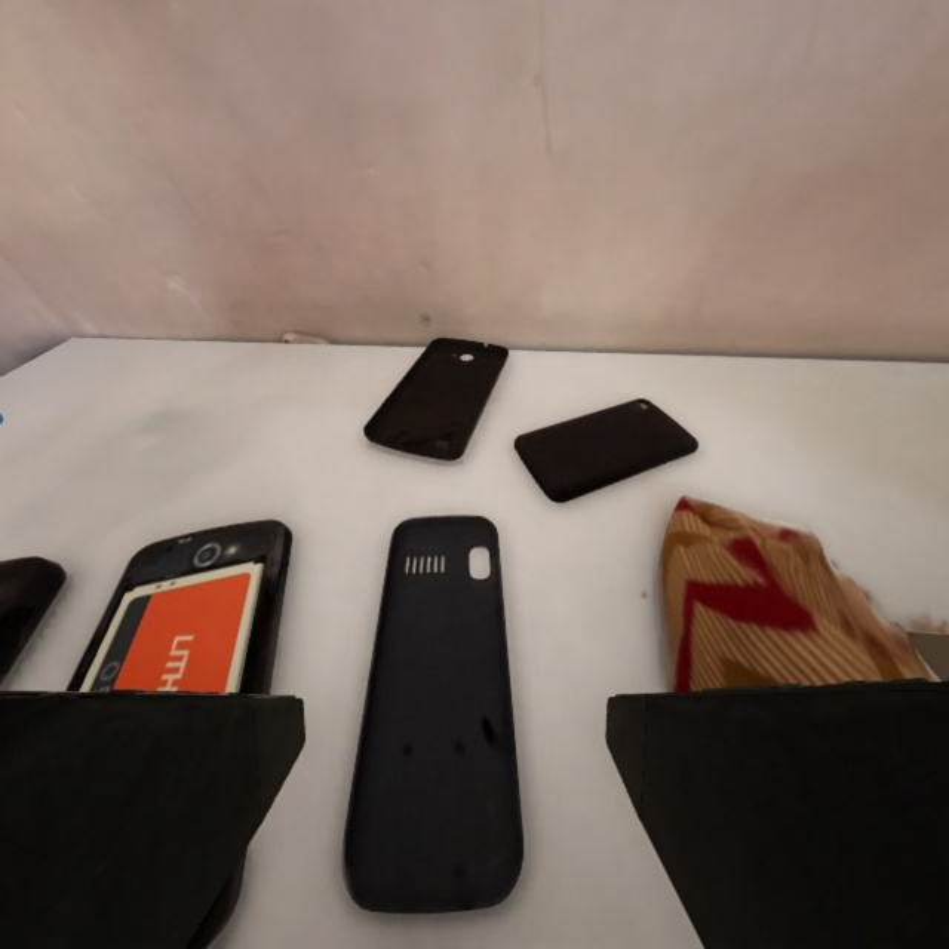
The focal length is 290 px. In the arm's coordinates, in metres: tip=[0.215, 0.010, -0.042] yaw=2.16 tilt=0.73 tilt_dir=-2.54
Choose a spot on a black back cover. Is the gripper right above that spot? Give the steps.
Black back cover: pixel (450, 708)
Going straight down, the gripper lands at: (463, 692)
Offset right in the picture ≈ -0.004 m
Offset up in the picture ≈ -0.004 m
Picture right, in the arm's axes = (cos(yaw), sin(yaw)) = (cos(2.16), sin(2.16)) = (-0.556, 0.831)
Picture up, in the arm's axes = (-sin(yaw), cos(yaw)) = (-0.831, -0.556)
Move = offset right × picture right + offset up × picture up = -0.004 × (-0.556, 0.831) + (-0.004) × (-0.831, -0.556) = (0.006, -0.001) m
Target = tip + move = (0.215, 0.010) + (0.006, -0.001) = (0.221, 0.009) m
Distance to move = √(0.006² + (-0.001)²) = 0.006 m
Lined up (within 0.02 m)? 0.006 < 0.02, so yes
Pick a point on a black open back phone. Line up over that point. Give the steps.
Black open back phone: pixel (187, 561)
Going straight down, the gripper lands at: (463, 692)
Offset right in the picture ≈ -0.126 m
Offset up in the picture ≈ 0.048 m
Picture right, in the arm's axes = (cos(yaw), sin(yaw)) = (cos(2.16), sin(2.16)) = (-0.556, 0.831)
Picture up, in the arm's axes = (-sin(yaw), cos(yaw)) = (-0.831, -0.556)
Move = offset right × picture right + offset up × picture up = -0.126 × (-0.556, 0.831) + 0.048 × (-0.831, -0.556) = (0.030, -0.131) m
Target = tip + move = (0.215, 0.010) + (0.030, -0.131) = (0.245, -0.121) m
Distance to move = √(0.030² + (-0.131)²) = 0.134 m
Lined up to begin with (within 0.02 m)? 0.134 ≥ 0.02, so no
